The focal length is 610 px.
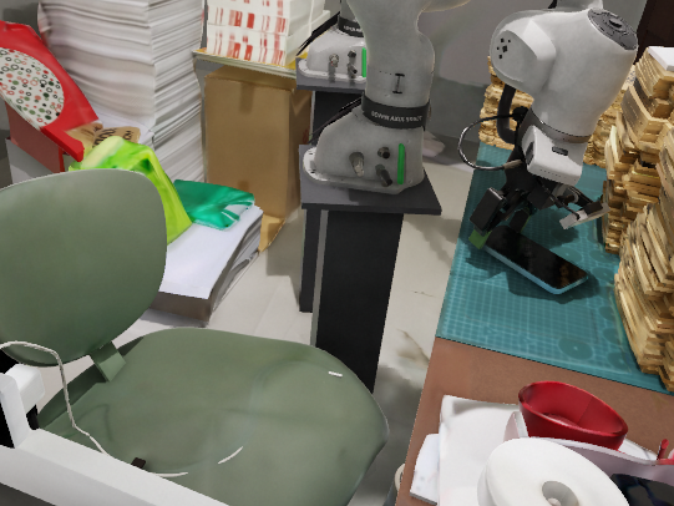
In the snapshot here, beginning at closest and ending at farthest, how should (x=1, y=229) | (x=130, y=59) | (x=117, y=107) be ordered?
(x=1, y=229)
(x=130, y=59)
(x=117, y=107)

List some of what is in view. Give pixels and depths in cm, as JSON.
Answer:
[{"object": "green bag", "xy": [228, 210], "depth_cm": 203.9}, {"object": "red package", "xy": [24, 76], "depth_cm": 184.1}, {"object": "black phone", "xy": [523, 253], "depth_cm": 91.4}]

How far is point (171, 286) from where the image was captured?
174.0 cm

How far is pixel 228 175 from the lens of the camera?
7.965 ft

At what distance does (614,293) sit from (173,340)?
0.718 metres

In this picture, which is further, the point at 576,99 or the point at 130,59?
the point at 130,59

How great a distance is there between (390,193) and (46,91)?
1.339 metres

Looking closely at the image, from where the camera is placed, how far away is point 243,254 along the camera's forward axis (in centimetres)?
209.5

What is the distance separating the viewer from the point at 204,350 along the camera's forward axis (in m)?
1.048

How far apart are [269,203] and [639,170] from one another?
1699mm

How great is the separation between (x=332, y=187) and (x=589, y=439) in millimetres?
634

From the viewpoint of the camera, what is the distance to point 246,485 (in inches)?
33.24

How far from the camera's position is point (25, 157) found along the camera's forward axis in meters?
1.938

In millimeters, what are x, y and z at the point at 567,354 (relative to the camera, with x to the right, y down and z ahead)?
(282, 124, 741)

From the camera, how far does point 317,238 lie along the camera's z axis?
181.7cm

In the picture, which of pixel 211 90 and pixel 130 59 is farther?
pixel 211 90

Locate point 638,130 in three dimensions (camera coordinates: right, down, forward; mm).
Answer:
(438, -178, 886)

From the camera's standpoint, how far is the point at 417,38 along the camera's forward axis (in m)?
0.945
